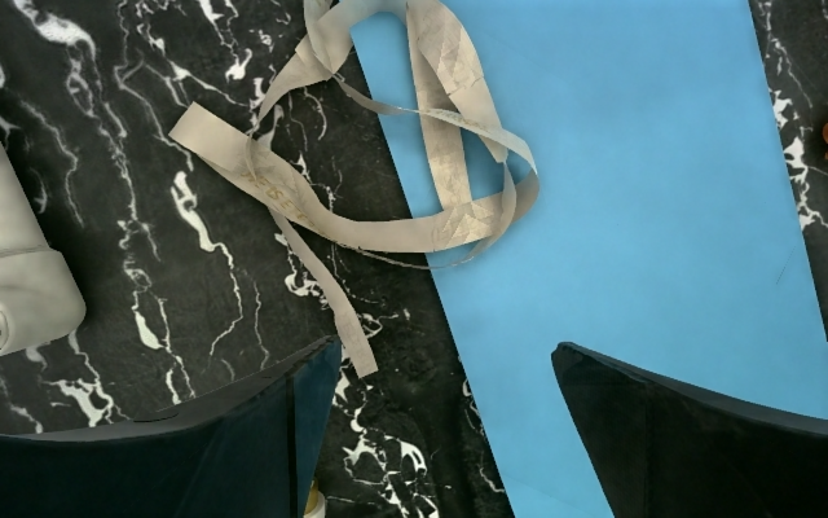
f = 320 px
Query: Does the direction the gripper faces take it within 0.04 m of the surface at <509, 26>? (Y/N)
Result: N
Query: Operator question: is the cream ribbon near <290, 197> on the right of the gripper? (Y/N)
Result: N
Query: In order to align with the surface at <648, 109>, should the arm translate left or right? Tell me briefly.
Result: Relative to the end effector, the surface at <648, 109> falls on the right.
Query: Before grasping the surface at <339, 389>, should you move the gripper right? (Y/N)
Result: N
